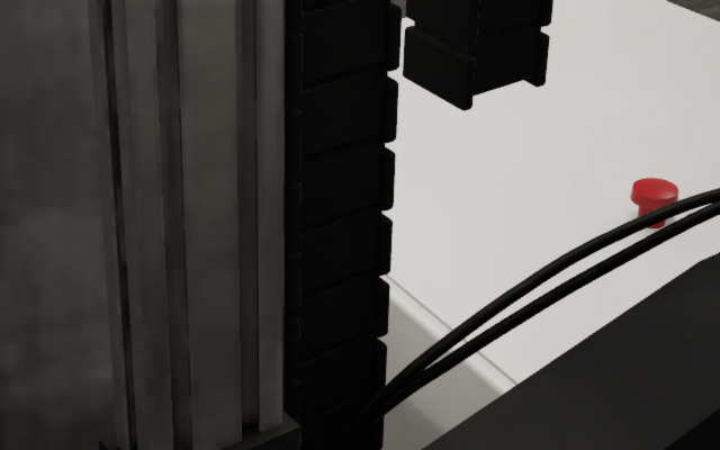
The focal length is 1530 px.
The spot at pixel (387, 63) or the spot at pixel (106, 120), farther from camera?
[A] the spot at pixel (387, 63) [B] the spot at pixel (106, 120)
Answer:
A
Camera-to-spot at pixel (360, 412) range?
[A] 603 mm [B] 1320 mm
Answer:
A
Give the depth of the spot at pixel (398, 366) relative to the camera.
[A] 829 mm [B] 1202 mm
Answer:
B
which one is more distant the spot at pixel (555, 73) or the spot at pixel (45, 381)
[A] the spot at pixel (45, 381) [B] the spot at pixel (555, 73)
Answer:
B
